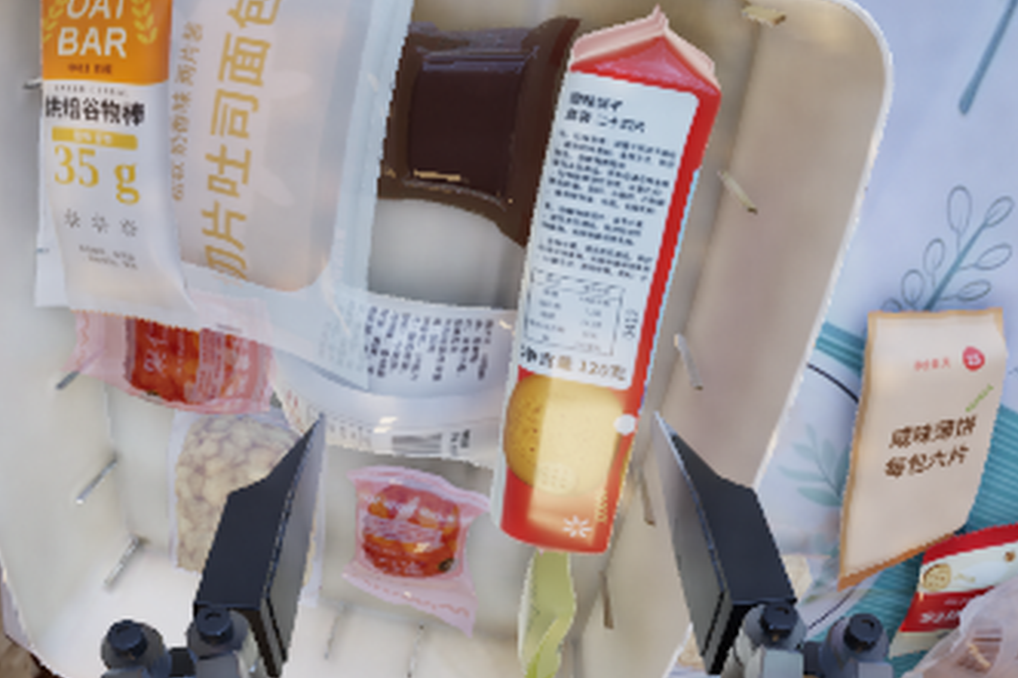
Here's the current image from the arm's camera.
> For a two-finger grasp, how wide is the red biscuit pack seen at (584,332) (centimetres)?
Something like 3.8 cm.
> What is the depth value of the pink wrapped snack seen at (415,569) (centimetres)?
The depth is 30.9 cm.
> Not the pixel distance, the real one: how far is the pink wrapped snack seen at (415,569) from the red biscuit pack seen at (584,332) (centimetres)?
That's roughly 15.3 cm.
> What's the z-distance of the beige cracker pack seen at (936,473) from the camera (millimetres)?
274 mm, roughly.
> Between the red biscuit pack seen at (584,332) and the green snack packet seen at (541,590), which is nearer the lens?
The red biscuit pack is closer.
